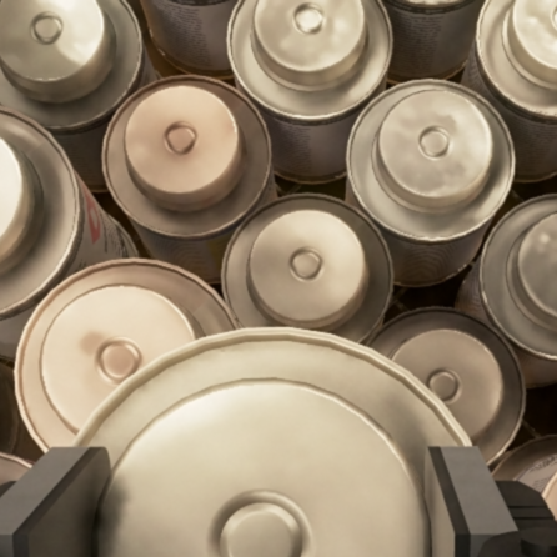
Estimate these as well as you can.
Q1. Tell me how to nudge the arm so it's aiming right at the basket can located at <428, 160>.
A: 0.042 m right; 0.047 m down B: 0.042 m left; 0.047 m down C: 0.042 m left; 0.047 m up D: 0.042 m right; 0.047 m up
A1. D

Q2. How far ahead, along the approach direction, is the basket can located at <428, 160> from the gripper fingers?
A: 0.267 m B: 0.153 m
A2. A

